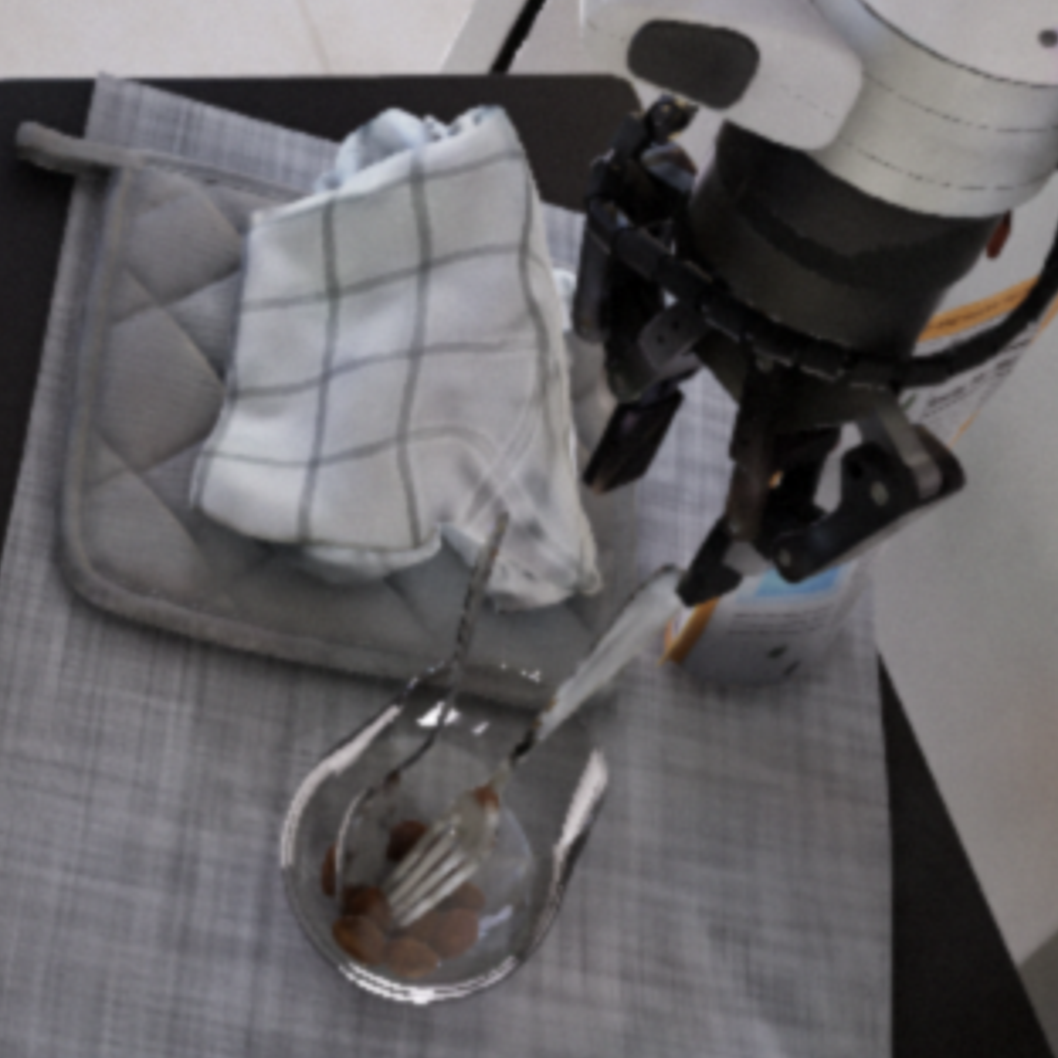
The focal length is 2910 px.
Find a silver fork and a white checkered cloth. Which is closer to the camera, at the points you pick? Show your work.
Silver fork: pixel (656, 595), depth ≈ 88.6 cm
White checkered cloth: pixel (425, 279), depth ≈ 102.8 cm
Compare the depths: 88.6 < 102.8
Closer: silver fork
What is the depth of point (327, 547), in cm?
100.2
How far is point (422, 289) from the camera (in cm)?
102.6
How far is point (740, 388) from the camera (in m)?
0.804
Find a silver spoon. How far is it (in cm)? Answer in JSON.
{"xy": [483, 571], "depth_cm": 86.9}
